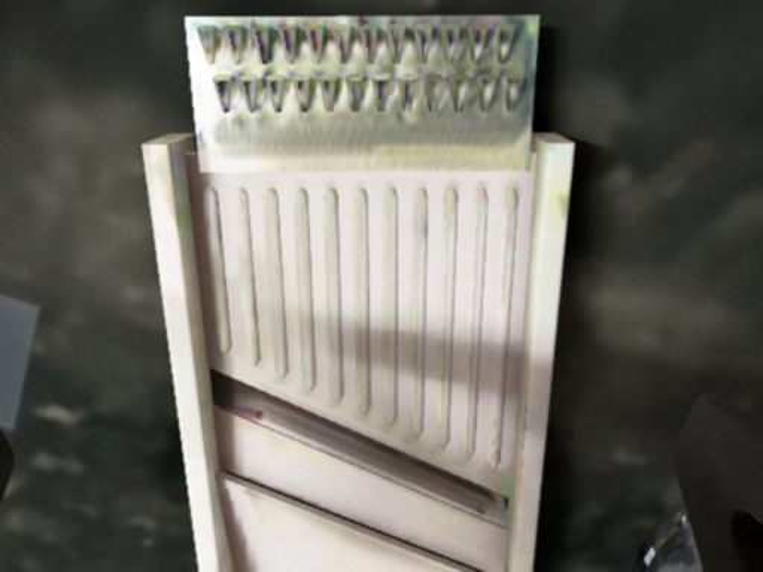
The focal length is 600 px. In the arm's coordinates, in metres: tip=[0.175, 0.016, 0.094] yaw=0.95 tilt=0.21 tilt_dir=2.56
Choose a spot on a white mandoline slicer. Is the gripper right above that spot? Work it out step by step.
White mandoline slicer: pixel (336, 367)
Going straight down, the gripper lands at: (357, 291)
Offset right in the image ≈ -0.005 m
Offset up in the image ≈ -0.020 m
Image right, in the arm's axes = (cos(yaw), sin(yaw)) = (cos(0.95), sin(0.95)) = (0.582, 0.813)
Image up, in the arm's axes = (-sin(yaw), cos(yaw)) = (-0.813, 0.582)
Move = offset right × image right + offset up × image up = -0.005 × (0.582, 0.813) + (-0.020) × (-0.813, 0.582) = (0.013, -0.016) m
New position = tip + move = (0.175, 0.016) + (0.013, -0.016) = (0.188, 0.000) m
Distance to move = √(0.013² + (-0.016)²) = 0.021 m
Lined up (within 0.02 m)? 0.021 ≥ 0.02, so no
